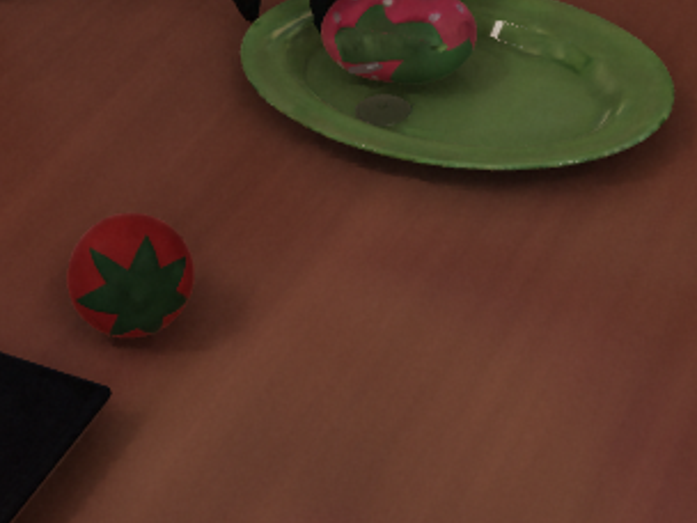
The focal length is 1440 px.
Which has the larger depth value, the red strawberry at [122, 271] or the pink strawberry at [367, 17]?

The pink strawberry

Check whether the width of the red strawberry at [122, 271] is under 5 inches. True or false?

True

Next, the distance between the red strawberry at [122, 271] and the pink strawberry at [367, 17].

8.4 inches

